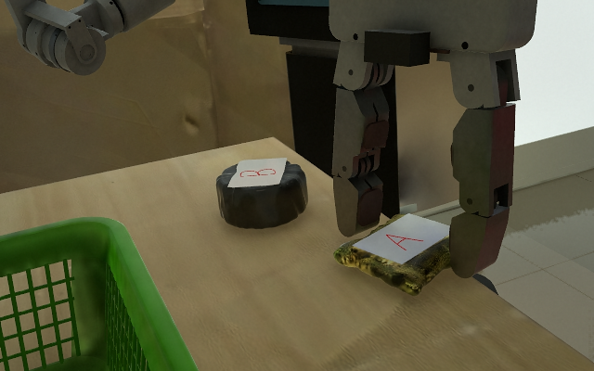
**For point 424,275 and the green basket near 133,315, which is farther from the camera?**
point 424,275

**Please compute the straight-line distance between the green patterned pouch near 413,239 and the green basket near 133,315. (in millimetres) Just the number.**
256

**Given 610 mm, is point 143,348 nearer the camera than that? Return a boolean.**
True

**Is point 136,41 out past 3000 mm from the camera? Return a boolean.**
False

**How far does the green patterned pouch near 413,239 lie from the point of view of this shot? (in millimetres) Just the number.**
521

